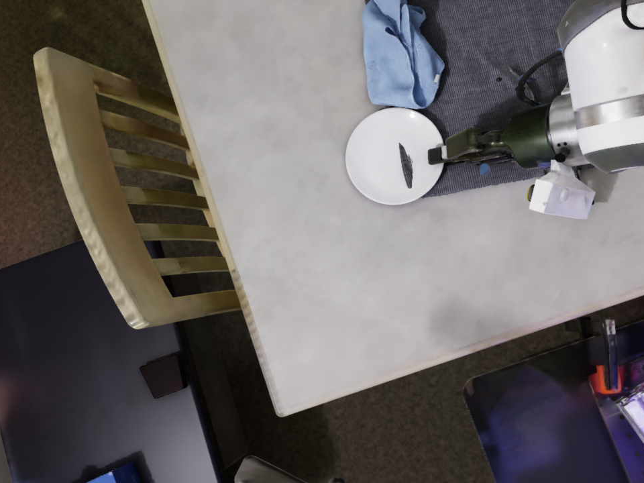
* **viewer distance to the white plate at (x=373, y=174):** 98.1 centimeters
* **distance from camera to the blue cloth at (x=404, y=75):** 96.1 centimeters
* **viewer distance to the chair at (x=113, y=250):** 90.1 centimeters
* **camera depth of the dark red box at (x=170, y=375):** 128.9 centimeters
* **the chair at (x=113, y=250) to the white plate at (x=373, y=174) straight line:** 37.4 centimeters
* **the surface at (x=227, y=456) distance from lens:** 155.6 centimeters
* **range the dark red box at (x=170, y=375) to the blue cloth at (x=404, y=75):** 71.0 centimeters
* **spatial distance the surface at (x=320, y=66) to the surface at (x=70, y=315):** 72.9 centimeters
